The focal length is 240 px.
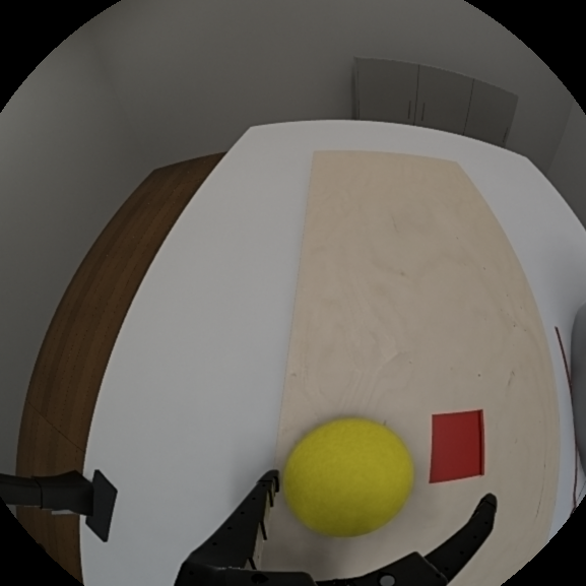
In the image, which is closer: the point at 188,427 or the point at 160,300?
the point at 188,427

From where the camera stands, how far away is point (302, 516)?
0.295ft

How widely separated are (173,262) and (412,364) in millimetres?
265

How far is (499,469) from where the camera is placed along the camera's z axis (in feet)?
0.300

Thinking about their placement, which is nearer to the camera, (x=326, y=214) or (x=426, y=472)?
(x=426, y=472)

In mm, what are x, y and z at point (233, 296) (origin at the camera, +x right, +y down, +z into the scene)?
(-55, 3, 218)

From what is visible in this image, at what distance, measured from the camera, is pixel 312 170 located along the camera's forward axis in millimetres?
303

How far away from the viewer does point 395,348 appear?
159mm

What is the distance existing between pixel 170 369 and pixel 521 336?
31.3cm

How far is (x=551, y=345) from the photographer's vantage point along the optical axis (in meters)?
0.136

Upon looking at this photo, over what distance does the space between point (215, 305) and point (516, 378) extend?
272 mm

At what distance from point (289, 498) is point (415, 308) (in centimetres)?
16.0

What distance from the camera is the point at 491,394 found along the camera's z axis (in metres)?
0.124

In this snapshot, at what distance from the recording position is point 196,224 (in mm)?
291

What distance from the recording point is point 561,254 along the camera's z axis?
0.188 metres

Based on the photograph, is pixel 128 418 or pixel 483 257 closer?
pixel 128 418

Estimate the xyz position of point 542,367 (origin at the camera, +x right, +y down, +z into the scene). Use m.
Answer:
(0.219, 0.061, 0.121)
